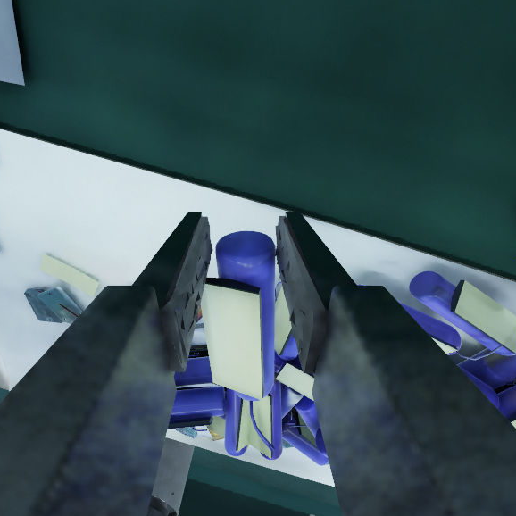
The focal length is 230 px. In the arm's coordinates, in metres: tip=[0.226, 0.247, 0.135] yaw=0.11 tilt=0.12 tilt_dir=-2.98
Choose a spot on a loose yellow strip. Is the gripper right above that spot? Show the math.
Loose yellow strip: pixel (70, 274)
Going straight down, the gripper lands at: (257, 179)
Error right in the image: about -0.141 m
Error up in the image: about -0.074 m
Image right, in the arm's axes = (cos(yaw), sin(yaw)) = (cos(0.11), sin(0.11)) = (0.994, 0.110)
Image up, in the arm's axes = (-sin(yaw), cos(yaw)) = (-0.110, 0.994)
Move = error right * image right + error up * image up = -0.141 * (0.994, 0.110) + (-0.074) * (-0.110, 0.994) = (-0.132, -0.089) m
New position = tip + move = (0.226, 0.247) + (-0.132, -0.089) = (0.094, 0.158) m
Length of the move = sqrt((-0.132)^2 + (-0.089)^2) = 0.159 m
Lined up (within 0.02 m)? 0.159 >= 0.02, so no
